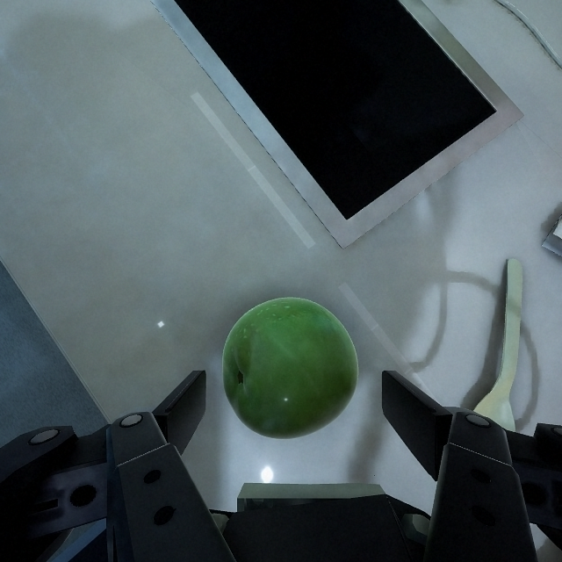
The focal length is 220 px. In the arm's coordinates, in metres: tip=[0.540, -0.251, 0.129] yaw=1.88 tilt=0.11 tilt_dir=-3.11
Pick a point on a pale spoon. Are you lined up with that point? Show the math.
Pale spoon: pixel (499, 397)
Going straight down, the gripper lands at: (288, 361)
Error right in the image ≈ 0.143 m
Error up in the image ≈ -0.022 m
Image right, in the arm's axes = (cos(yaw), sin(yaw)) = (cos(1.88), sin(1.88)) = (-0.304, 0.953)
Image up, in the arm's axes = (-sin(yaw), cos(yaw)) = (-0.953, -0.304)
Move = error right * image right + error up * image up = 0.143 * (-0.304, 0.953) + (-0.022) * (-0.953, -0.304) = (-0.023, 0.143) m
New position = tip + move = (0.540, -0.251) + (-0.023, 0.143) = (0.517, -0.108) m
Length of the move = sqrt((-0.023)^2 + 0.143^2) = 0.145 m
Lined up (within 0.02 m)? 0.145 >= 0.02, so no
